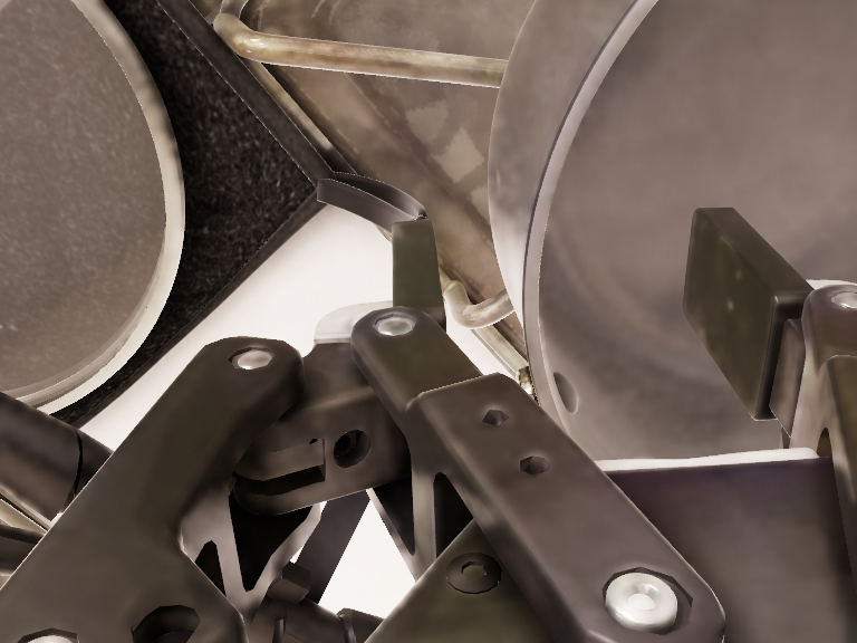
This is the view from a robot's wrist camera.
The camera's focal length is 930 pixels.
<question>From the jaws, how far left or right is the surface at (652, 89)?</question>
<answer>right 3.8 centimeters</answer>
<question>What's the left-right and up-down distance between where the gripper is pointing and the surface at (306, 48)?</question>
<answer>left 4.8 centimeters, up 2.1 centimeters</answer>
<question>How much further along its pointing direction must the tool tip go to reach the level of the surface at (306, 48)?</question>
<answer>about 8.1 centimeters</answer>
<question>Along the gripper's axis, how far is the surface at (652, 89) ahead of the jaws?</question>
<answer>about 7.5 centimeters</answer>
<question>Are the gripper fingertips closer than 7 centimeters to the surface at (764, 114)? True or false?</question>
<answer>false</answer>
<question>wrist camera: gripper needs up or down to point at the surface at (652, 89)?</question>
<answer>up</answer>
